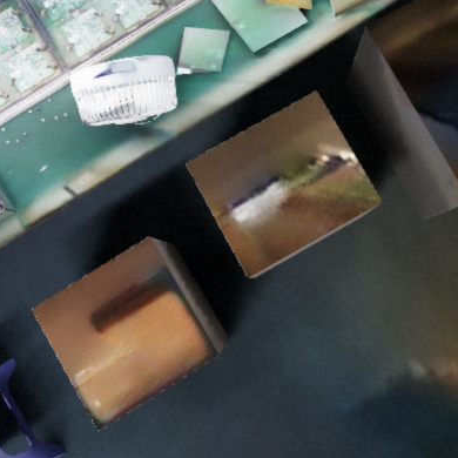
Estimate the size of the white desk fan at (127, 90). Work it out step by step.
True size ~ 23.4 cm
Opposite edges: (74, 97), (174, 84)
Size in pixels = sqrt((174 - 74)**2 + (97 - 84)**2) = 101 px
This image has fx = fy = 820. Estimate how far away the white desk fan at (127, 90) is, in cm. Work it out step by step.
Distance from the camera = focal length * true size / size in pixels = 820 * 23.4 / 101 = 190.0 cm
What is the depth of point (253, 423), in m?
2.619
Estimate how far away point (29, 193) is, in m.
2.029
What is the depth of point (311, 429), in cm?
260.8
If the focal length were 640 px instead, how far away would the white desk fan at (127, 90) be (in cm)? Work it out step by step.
Distance from the camera = focal length * true size / size in pixels = 640 * 23.4 / 101 = 148.3 cm
